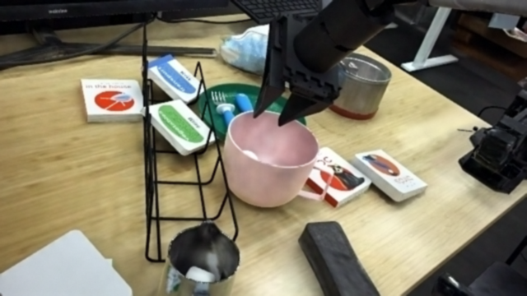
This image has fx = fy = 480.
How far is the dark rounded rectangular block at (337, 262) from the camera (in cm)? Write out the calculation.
Physical size ≈ 5.6 cm
Opposite edges: (315, 275), (354, 253)
Size in pixels = √((354 − 315)² + (275 − 253)²) = 45 px
Depth = focal length × physical size / size in pixels = 480 × 5.6 / 45 = 59.7 cm
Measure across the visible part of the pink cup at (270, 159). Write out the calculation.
Physical size ≈ 12.2 cm
Opposite edges: (223, 159), (317, 159)
Size in pixels = 317 − 223 = 94 px
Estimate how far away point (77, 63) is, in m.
0.830
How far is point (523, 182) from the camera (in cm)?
87.6
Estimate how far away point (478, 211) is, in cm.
76.9
